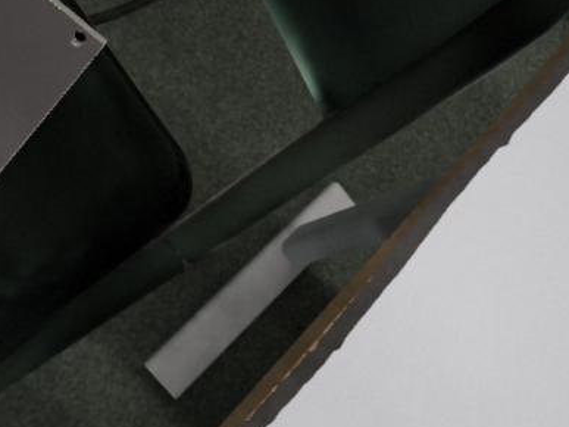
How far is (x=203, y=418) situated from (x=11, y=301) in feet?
1.698

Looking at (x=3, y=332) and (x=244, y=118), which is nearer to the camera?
(x=3, y=332)

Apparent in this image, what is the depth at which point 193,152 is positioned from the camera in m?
0.939

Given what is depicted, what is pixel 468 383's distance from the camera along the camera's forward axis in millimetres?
284

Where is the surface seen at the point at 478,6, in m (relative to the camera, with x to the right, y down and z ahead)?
(0.073, -0.078, 0.270)

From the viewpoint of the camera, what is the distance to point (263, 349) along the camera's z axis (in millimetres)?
932

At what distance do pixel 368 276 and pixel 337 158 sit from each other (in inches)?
2.10

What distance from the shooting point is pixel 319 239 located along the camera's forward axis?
0.853m

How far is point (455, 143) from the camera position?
1149 millimetres

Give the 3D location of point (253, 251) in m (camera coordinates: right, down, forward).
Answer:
(-0.042, 0.051, 0.952)

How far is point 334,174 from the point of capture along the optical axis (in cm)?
103.4

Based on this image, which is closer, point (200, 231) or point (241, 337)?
point (200, 231)

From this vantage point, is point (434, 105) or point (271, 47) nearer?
point (434, 105)

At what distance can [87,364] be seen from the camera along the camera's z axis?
0.825 meters

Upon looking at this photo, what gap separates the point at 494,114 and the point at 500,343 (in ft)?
3.175

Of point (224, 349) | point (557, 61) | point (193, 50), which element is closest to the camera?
point (557, 61)

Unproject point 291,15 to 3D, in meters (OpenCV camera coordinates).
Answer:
(0.003, -0.086, 0.307)

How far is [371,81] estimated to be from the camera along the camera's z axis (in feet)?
0.977

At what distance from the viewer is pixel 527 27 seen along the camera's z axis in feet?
0.867

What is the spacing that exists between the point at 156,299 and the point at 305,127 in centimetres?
33.6

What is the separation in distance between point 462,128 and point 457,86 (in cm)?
91.1

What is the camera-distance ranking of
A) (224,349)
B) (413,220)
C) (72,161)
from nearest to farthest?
(413,220), (72,161), (224,349)

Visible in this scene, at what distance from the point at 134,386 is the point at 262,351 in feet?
0.583
